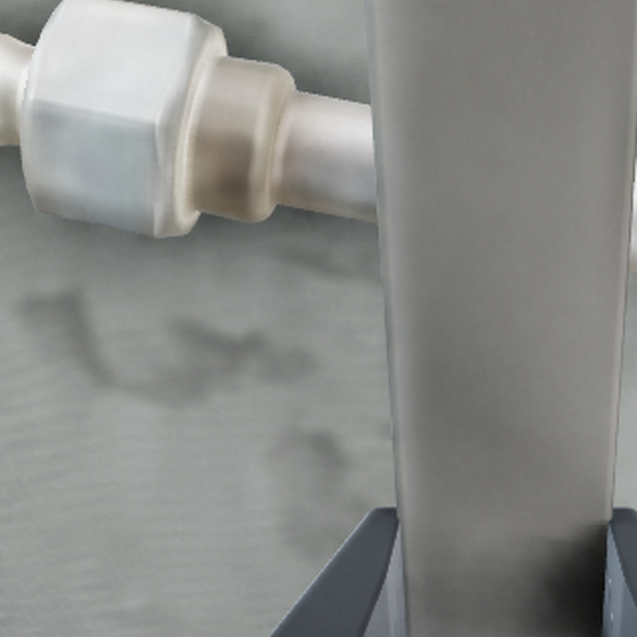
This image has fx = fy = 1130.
the point at (109, 565) depth estimate: 7.0 inches.
camera range to the metal tube near (217, 135): 4.9 inches.
which nearer the point at (347, 527) vs the point at (383, 529): The point at (383, 529).
